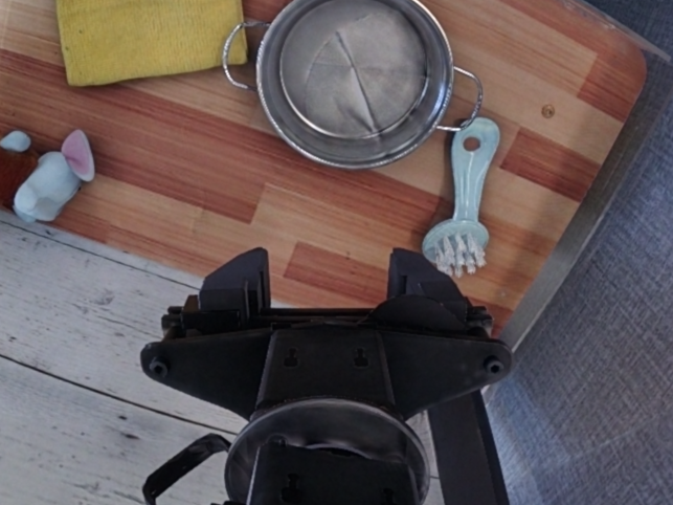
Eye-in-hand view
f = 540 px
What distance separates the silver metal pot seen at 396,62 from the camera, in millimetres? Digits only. 279
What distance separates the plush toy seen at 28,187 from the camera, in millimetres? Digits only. 277
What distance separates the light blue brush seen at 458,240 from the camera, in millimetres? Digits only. 307
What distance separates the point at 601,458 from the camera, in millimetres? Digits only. 289
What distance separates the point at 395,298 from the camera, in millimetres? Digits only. 146
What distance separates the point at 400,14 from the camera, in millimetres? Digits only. 266
